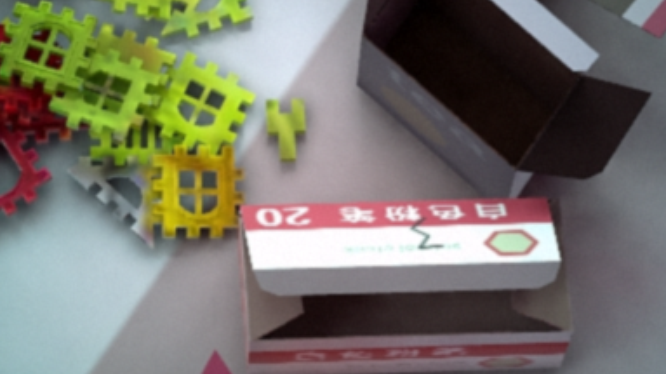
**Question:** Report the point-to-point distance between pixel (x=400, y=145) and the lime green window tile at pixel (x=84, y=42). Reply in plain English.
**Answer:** I'd say 0.19 metres.

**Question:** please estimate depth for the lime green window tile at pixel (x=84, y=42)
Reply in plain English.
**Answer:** That's 1.96 metres.

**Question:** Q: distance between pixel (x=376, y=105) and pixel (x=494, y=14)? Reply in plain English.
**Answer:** 0.09 metres

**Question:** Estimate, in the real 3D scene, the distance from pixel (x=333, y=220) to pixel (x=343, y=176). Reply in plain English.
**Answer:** Around 0.10 metres.

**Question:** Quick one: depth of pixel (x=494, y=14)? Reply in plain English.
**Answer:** Close to 1.94 metres.

